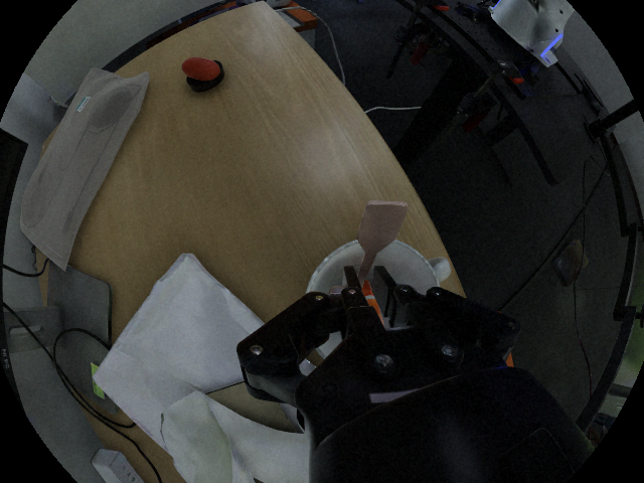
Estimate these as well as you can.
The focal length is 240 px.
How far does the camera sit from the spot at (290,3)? 0.550 m.
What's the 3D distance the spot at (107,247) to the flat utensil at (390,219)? 0.395 m.
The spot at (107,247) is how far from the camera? 0.260 m.
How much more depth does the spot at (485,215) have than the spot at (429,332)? 0.973 m.
